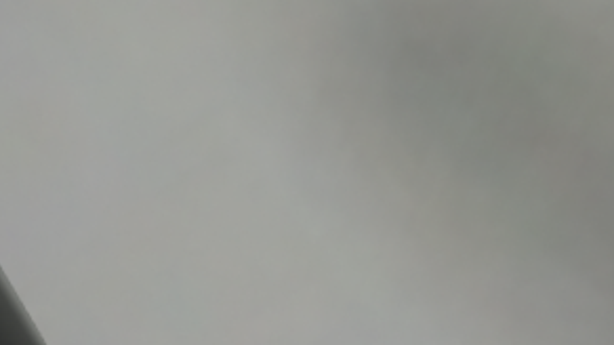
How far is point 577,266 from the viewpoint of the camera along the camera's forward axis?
161mm

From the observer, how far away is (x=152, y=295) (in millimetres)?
185

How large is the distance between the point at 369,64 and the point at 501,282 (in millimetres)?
30

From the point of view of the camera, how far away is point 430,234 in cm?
16.6

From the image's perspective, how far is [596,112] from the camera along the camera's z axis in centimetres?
15.4

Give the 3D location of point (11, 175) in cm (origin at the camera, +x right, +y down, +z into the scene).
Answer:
(-3.9, 0.0, 18.7)

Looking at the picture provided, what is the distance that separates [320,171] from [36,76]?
0.128 ft

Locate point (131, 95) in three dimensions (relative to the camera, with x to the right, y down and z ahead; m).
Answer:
(-0.021, -0.009, 0.176)

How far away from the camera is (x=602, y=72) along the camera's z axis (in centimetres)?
15.2

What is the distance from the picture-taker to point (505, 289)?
165 mm

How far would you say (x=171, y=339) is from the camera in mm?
186

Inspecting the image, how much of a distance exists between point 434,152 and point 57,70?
0.162ft

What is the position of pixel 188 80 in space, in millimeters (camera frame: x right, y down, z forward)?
(-14, -11, 172)

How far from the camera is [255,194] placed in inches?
6.84

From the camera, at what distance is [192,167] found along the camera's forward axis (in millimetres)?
176
